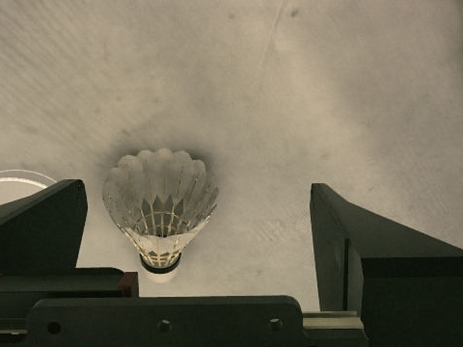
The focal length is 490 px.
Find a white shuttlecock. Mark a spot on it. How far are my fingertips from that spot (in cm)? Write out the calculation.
Where the fingertips would meet: pixel (201, 222), depth: about 18.4 cm
White shuttlecock: pixel (164, 265), depth: about 30.7 cm
Forward = object depth - fingertip depth = 30.7 - 18.4 = 12.3 cm
Right of the fingertips: about -3.1 cm
Down from the fingertips: about 3.9 cm
Distance = sqrt(forward^2 + right^2 + down^2) = sqrt(12.3^2 + (-3.1)^2 + 3.9^2) = 13.3 cm
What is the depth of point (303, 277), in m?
0.365
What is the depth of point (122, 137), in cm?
28.0
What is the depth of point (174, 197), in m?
0.303
